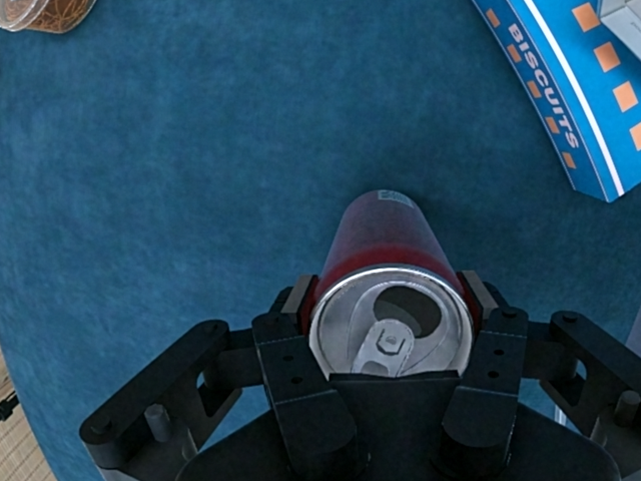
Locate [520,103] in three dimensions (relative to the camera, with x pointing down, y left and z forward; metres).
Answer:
(-0.095, -0.134, 0.227)

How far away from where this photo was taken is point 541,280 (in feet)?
0.852

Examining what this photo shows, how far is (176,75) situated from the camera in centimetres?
25.7

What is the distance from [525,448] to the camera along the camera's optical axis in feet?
0.183

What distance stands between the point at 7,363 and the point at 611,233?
696 millimetres

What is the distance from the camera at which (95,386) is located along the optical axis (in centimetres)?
36.2

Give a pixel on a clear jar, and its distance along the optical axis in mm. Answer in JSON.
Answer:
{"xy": [79, 2], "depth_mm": 231}

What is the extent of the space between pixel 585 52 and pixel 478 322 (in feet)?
0.578

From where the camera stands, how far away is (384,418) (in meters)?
0.071

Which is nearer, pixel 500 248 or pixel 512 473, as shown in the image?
pixel 512 473

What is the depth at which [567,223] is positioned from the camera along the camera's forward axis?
0.802 ft

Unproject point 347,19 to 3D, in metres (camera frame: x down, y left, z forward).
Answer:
(-0.148, -0.014, 0.230)

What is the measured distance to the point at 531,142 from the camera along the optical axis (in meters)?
0.233

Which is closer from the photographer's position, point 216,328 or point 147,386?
point 147,386

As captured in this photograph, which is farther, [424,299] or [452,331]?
[424,299]

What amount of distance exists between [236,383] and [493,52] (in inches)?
9.72

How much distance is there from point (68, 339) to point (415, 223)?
15.07 inches

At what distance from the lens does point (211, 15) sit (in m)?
0.241
